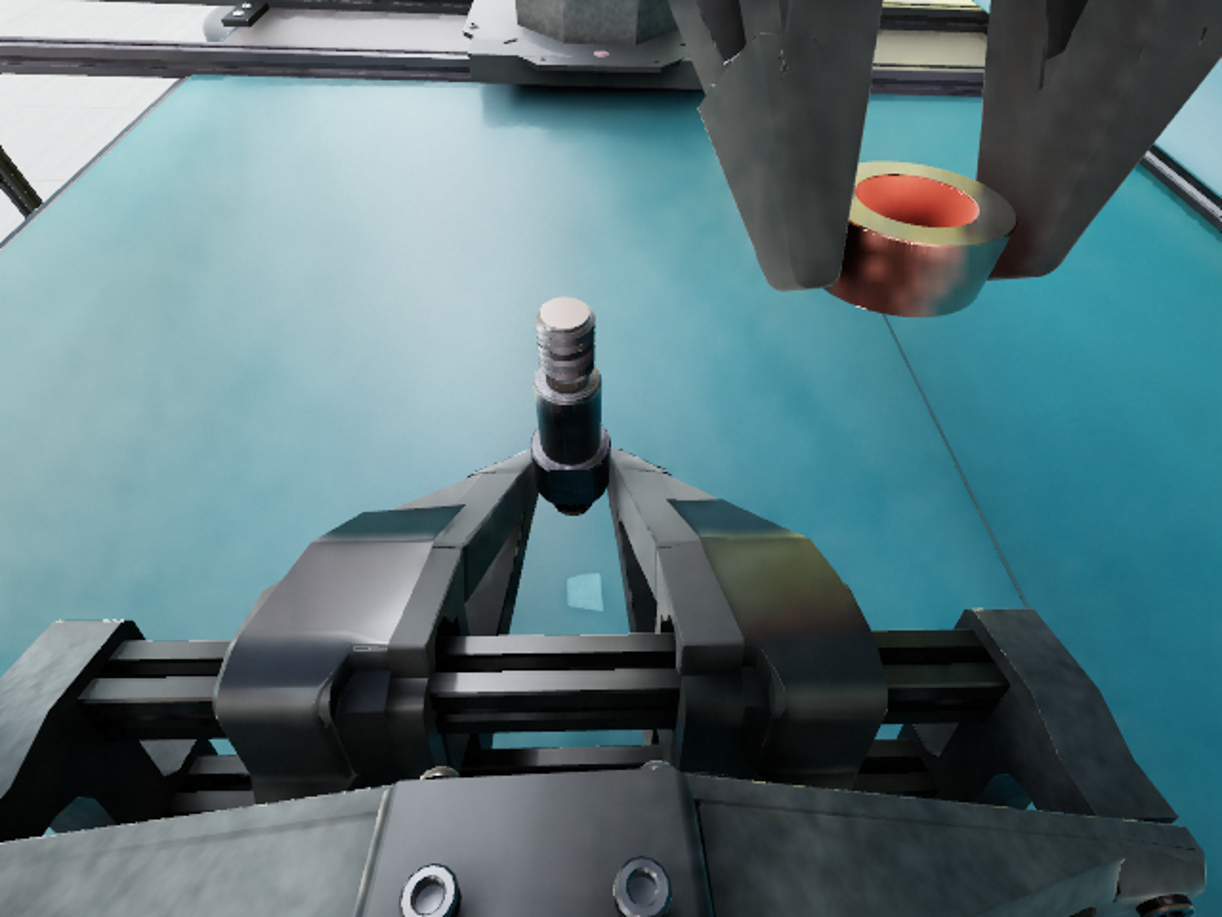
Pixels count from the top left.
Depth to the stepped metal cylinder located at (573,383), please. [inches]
The stepped metal cylinder located at (573,383) lies at roughly 4.8 inches from the camera.
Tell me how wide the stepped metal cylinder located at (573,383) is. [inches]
The span of the stepped metal cylinder located at (573,383) from edge to edge is 0.6 inches.
